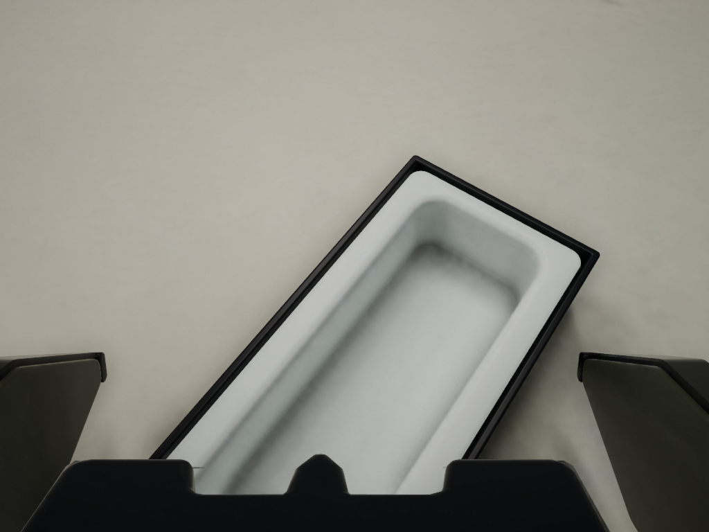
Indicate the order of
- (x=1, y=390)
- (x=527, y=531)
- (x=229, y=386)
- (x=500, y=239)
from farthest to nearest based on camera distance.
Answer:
(x=500, y=239) → (x=229, y=386) → (x=1, y=390) → (x=527, y=531)

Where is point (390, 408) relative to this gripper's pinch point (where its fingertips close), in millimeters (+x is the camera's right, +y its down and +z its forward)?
(10, 11, 11)

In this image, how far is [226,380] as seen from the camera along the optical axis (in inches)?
4.78

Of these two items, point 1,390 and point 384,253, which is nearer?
point 1,390

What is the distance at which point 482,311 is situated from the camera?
150 millimetres

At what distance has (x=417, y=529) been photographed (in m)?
0.036

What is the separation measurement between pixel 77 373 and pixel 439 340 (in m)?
0.074

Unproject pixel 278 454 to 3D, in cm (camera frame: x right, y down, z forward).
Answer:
(-1.5, 3.8, 13.2)

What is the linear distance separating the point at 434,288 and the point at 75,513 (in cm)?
12.1

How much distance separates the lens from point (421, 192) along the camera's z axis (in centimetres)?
14.6

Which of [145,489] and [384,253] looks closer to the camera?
[145,489]

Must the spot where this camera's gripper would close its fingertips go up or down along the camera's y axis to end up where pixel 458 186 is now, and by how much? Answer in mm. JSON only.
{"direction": "up", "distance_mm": 37}

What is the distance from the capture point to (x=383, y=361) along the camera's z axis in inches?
5.65

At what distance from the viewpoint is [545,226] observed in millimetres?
141

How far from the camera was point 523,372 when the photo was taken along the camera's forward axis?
123mm

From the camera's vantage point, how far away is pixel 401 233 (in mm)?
143

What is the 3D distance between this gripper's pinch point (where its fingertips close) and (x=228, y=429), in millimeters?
24

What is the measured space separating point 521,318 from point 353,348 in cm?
3.7

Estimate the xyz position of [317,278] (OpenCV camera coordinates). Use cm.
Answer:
(-0.8, 0.2, 13.4)

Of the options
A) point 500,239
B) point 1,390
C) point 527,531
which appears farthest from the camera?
point 500,239

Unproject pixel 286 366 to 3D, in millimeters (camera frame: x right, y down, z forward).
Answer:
(-13, 19, 124)

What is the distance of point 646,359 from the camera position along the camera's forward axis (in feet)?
0.329

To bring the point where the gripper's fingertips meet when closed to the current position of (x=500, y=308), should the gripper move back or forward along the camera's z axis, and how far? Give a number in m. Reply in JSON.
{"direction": "forward", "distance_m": 0.024}

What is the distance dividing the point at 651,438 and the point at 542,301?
4.0 centimetres

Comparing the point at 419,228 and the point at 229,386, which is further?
the point at 419,228

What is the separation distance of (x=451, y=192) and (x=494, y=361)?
4.1cm

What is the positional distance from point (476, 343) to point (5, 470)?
0.094 m
